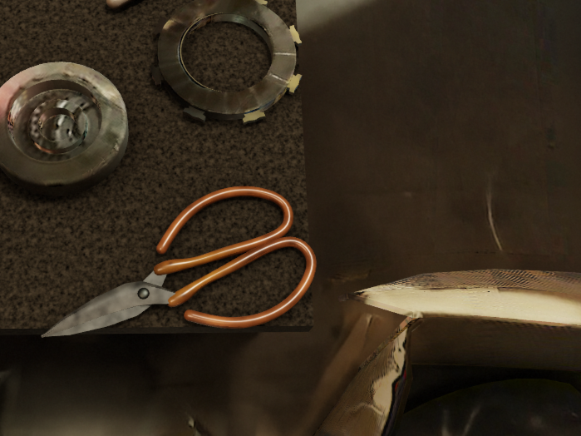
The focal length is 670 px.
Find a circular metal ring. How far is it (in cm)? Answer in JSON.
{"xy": [253, 106], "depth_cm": 52.1}
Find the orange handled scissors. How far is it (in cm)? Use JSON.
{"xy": [80, 319], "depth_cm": 45.6}
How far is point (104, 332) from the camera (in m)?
0.479
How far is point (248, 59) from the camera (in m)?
0.550
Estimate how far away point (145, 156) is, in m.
0.511
